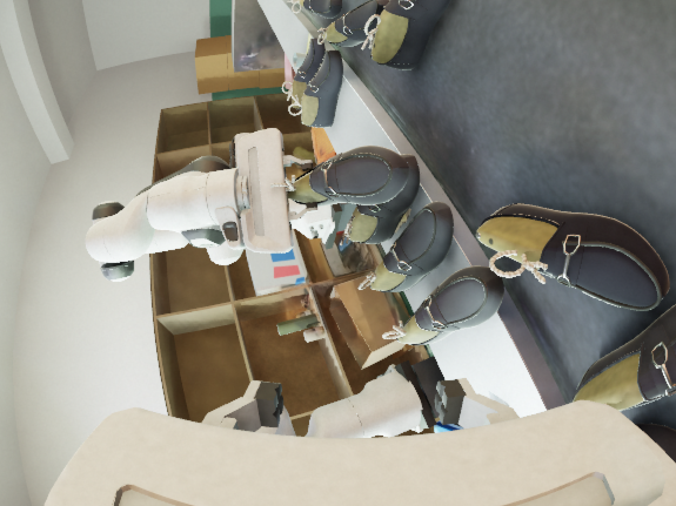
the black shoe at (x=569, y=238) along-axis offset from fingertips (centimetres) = 11.3
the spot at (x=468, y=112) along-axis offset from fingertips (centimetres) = 30.2
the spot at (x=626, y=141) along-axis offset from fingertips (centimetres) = 8.9
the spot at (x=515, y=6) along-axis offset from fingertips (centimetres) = 17.8
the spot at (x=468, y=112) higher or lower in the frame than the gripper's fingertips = higher
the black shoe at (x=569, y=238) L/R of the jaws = right
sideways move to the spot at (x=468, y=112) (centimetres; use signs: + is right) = 17.2
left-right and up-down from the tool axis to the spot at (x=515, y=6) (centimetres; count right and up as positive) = (20.3, 33.9)
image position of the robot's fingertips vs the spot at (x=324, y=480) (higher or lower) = higher
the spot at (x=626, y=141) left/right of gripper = right
